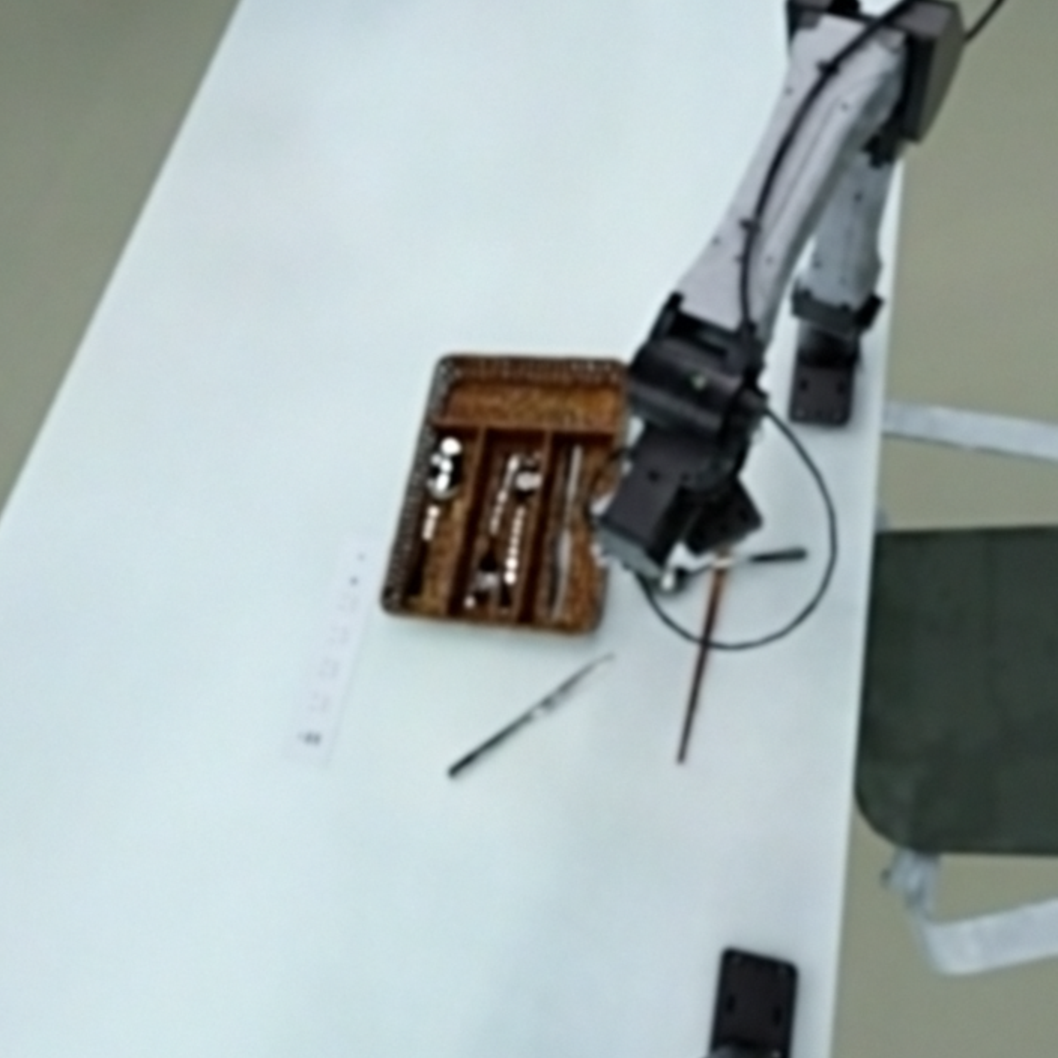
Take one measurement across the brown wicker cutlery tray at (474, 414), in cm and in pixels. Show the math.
Real size ~ 33.4 cm
Edge pixels: (487, 628), (526, 353)
Size in pixels = sqrt((526 - 487)**2 + (628 - 353)**2) = 278 px
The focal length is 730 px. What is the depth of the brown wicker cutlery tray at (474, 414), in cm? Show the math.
Distance = focal length * real size / size in pixels = 730 * 33.4 / 278 = 87.7 cm
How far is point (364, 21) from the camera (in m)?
1.196
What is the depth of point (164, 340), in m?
1.037
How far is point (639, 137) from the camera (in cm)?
102.1
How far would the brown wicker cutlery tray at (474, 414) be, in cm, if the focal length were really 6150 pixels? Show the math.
Distance = focal length * real size / size in pixels = 6150 * 33.4 / 278 = 738.9 cm
